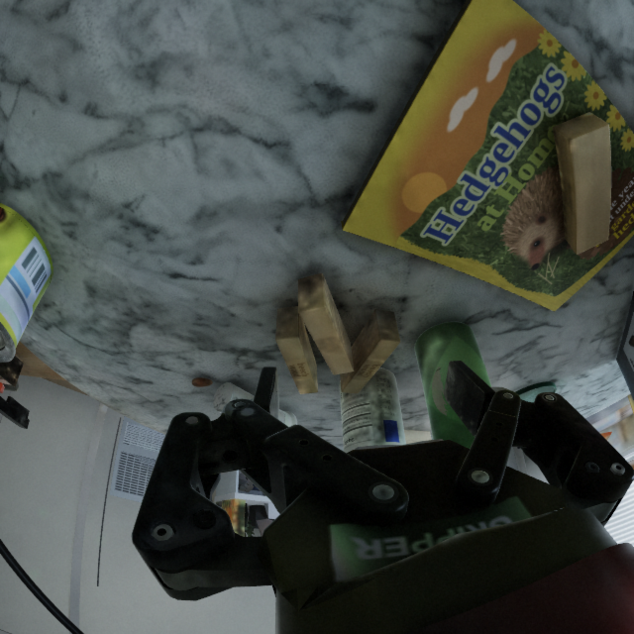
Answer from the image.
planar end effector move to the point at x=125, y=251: Left by 5 inches, up by 3 inches.
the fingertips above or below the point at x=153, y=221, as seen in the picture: Below.
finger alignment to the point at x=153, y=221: Left by 4 inches, up by 3 inches.
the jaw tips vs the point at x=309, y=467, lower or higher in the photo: Higher.
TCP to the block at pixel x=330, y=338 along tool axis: 1 inch.
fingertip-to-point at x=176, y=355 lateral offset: Left by 5 inches.
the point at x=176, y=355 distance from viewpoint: 10 inches.
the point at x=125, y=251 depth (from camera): 6 inches.
